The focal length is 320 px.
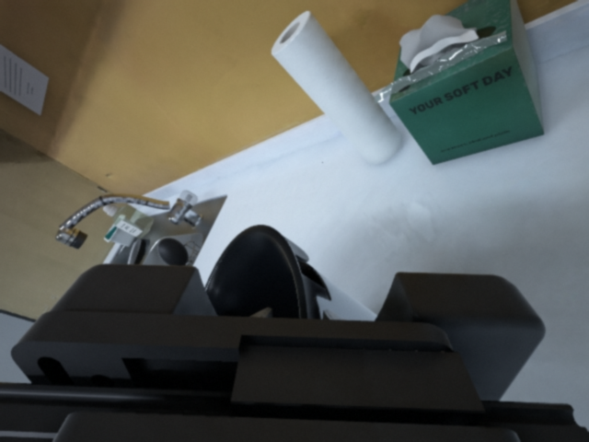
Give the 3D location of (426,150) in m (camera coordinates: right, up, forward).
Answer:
(0.163, 0.087, 0.391)

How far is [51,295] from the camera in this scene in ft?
4.385

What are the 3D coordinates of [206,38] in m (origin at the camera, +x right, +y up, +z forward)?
(-0.147, 0.306, 0.529)

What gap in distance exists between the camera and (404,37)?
33.2 centimetres

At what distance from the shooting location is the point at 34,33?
0.672 metres

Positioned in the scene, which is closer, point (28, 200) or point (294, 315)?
point (294, 315)

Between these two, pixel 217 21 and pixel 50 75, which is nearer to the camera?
pixel 217 21

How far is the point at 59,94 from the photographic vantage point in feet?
2.833

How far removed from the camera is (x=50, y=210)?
1.357 m

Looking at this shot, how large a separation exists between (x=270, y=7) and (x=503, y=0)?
0.946 ft

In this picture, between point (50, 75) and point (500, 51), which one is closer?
point (500, 51)

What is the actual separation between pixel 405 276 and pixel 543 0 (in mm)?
447

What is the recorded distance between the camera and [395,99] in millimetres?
342

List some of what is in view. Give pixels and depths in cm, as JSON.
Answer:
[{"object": "white paper towel roll", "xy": [315, 70], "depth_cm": 37.8}, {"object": "green tissue box", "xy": [480, 105], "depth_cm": 31.9}]

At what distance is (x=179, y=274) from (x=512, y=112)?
1.226 ft

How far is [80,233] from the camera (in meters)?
0.793

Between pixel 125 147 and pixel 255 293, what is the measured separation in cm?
94.0

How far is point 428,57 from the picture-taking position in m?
0.324
